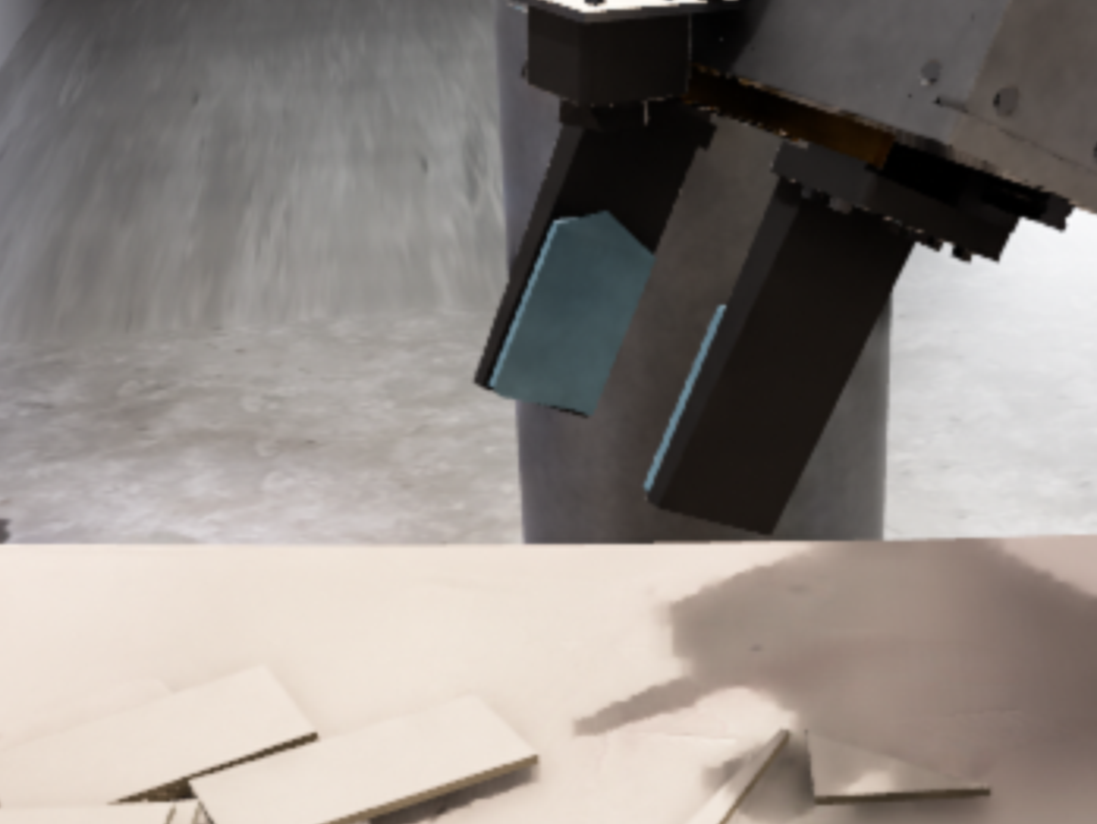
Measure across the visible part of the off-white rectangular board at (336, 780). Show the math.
True size ≈ 7.2 cm
Edges: (210, 821), (508, 725)
Size in the image = sqrt((508 - 210)^2 + (821 - 725)^2) = 313 px
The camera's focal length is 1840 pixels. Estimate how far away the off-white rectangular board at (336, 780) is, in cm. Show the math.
Depth = focal length * true size / size in the image = 1840 * 7.2 / 313 = 42.3 cm
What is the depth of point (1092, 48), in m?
0.306
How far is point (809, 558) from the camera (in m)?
0.499
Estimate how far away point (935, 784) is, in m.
0.395
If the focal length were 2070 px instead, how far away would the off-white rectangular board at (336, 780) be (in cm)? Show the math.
Depth = focal length * true size / size in the image = 2070 * 7.2 / 313 = 47.6 cm
